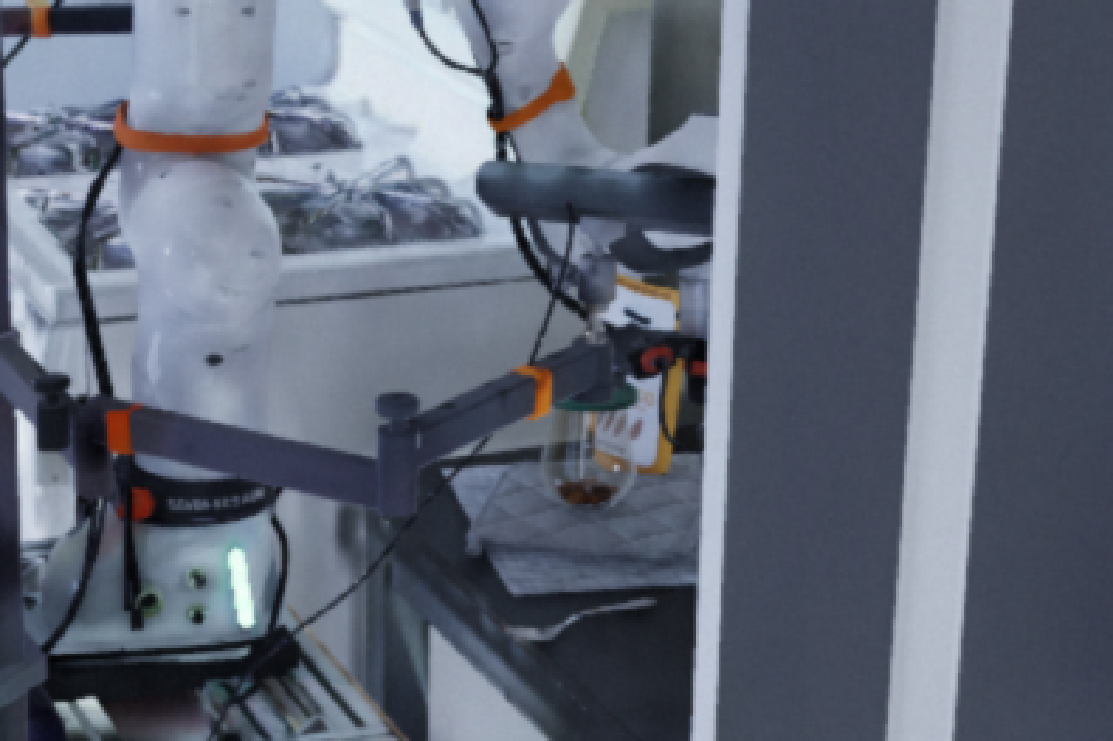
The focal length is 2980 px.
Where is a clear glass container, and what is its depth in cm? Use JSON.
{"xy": [595, 477], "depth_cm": 277.3}
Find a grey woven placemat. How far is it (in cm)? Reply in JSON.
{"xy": [522, 562], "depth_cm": 272.1}
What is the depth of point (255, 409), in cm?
239.1
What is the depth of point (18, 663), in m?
2.18
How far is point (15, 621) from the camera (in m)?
2.17
